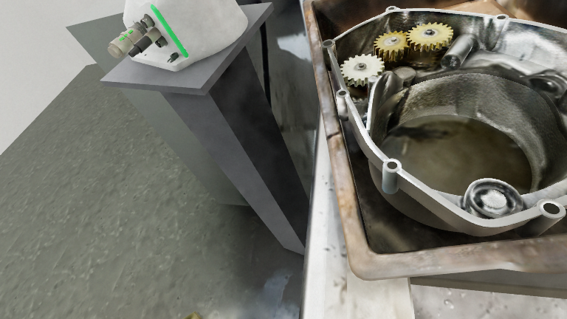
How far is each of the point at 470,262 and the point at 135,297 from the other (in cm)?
148.5

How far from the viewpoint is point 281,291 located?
3.541ft

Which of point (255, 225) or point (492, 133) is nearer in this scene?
point (492, 133)

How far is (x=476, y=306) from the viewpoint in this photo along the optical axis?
1.333 feet

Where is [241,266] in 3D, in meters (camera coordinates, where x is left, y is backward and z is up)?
(0.190, -1.188, -0.487)

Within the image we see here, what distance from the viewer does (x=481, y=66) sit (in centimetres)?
23.2

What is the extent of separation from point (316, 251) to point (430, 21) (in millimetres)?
253

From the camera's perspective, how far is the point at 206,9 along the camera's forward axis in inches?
14.15

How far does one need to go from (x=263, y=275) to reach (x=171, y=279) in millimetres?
461

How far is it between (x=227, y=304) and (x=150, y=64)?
1.026 metres

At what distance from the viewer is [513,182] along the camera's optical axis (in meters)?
0.214

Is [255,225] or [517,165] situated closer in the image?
[517,165]

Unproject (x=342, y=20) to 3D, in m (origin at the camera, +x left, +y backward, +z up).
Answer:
(-0.091, -0.401, 0.214)

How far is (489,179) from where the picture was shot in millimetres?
155

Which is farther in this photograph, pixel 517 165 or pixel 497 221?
pixel 517 165

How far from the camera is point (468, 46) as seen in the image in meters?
0.239

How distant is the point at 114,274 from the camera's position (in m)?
1.344

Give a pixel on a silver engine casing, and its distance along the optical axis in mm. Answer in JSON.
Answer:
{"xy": [466, 85], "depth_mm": 244}
